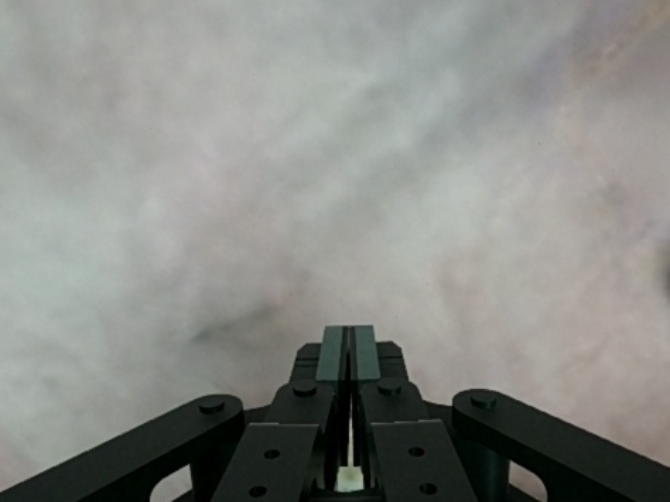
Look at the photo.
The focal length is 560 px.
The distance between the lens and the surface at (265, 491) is 3.1 inches.
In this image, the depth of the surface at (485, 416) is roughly 4.1 inches.
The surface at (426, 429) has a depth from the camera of 3.6 inches.
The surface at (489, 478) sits 4.1 inches from the camera.
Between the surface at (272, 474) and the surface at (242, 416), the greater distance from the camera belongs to the surface at (242, 416).
